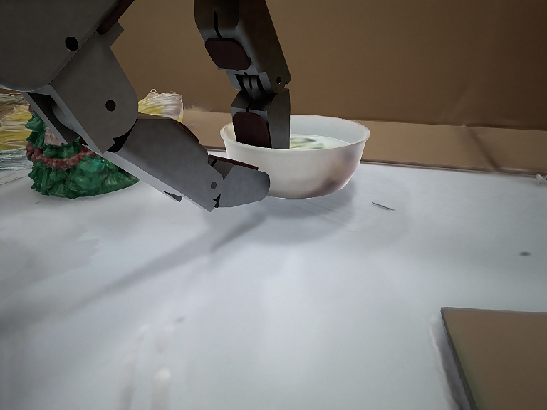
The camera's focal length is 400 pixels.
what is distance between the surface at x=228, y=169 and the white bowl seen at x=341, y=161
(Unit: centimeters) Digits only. 8.8
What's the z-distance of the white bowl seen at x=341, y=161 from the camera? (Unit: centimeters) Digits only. 29.0
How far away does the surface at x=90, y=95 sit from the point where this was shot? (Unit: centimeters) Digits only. 16.5
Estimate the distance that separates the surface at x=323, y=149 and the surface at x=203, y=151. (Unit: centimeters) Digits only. 8.9
